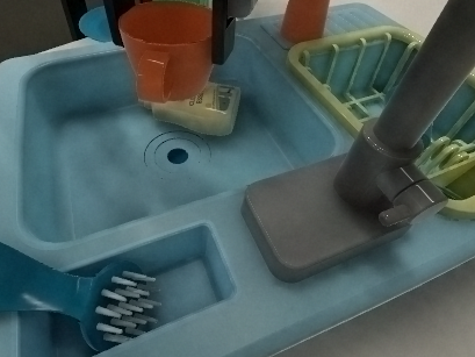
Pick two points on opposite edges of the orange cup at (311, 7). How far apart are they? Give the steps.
True span: about 3.5 cm
Edge pixels: (288, 2), (327, 12)
Span in pixels = sqrt((327 - 288)^2 + (12 - 2)^2) = 40 px
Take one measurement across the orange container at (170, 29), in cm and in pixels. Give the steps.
True span: about 4.6 cm
Edge pixels: (126, 52), (211, 50)
Span in pixels = sqrt((211 - 126)^2 + (52 - 50)^2) = 85 px
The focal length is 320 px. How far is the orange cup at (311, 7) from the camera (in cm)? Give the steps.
Distance = focal length * true span / span in pixels = 320 * 3.5 / 40 = 28.0 cm
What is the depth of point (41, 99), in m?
0.267
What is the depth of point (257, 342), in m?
0.132
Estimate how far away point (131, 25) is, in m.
0.189
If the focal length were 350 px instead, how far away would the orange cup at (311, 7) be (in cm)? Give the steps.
Distance = focal length * true span / span in pixels = 350 * 3.5 / 40 = 30.6 cm
